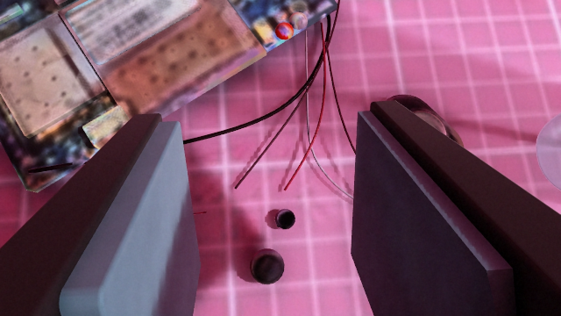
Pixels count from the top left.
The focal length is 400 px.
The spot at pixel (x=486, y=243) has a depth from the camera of 3.3 cm.
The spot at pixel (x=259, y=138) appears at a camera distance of 10.6 cm.
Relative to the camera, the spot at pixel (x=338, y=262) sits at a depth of 9.9 cm.
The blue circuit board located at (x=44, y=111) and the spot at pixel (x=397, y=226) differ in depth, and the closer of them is the spot at pixel (x=397, y=226).
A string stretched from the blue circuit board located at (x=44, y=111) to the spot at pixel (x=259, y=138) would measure 5.3 cm.
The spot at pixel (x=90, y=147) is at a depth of 9.9 cm.
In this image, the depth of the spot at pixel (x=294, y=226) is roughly 10.0 cm.
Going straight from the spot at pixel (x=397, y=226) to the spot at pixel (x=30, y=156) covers 9.0 cm.
